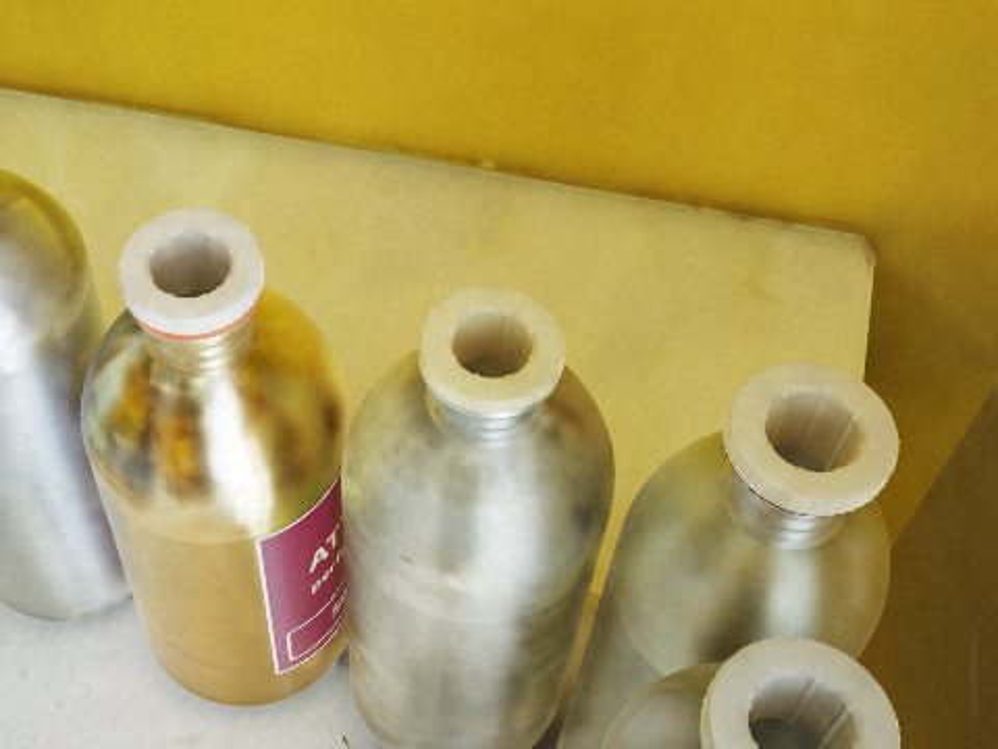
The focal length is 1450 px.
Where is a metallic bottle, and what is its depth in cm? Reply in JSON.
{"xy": [443, 593], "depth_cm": 36.7}
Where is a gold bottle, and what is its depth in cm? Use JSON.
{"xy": [208, 483], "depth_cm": 37.4}
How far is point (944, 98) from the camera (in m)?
0.525
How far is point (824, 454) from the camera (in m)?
0.317
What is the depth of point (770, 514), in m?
0.308
